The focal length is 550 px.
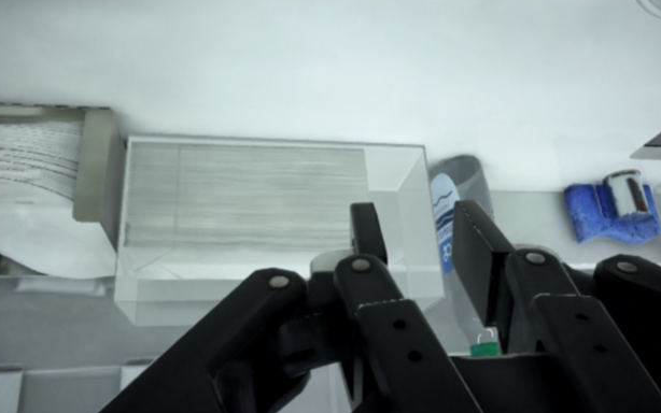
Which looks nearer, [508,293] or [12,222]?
[508,293]

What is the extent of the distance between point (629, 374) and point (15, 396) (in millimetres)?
608

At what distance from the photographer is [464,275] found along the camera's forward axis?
16.0 centimetres

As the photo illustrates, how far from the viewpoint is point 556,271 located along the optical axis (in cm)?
12.2

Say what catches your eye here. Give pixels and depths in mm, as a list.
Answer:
- napkin holder (98, 189): 463 mm

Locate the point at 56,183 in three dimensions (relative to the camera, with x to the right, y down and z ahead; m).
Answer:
(-0.229, -0.019, 0.463)

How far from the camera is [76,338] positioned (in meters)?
0.586

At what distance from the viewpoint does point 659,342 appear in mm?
123

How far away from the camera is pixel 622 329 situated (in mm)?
121

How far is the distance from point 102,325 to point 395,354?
0.576 metres

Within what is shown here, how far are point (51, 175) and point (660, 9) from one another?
0.444m

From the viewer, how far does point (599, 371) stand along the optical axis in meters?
0.084

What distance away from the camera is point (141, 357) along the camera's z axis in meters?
0.588

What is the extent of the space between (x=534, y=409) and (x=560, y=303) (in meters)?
0.023

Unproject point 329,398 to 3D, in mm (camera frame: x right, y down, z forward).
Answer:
(0, 209, 602)

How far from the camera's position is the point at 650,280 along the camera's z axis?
0.117 metres

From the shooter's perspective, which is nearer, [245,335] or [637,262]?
[245,335]

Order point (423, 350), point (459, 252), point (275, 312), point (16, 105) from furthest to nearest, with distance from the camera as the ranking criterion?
point (16, 105), point (459, 252), point (275, 312), point (423, 350)
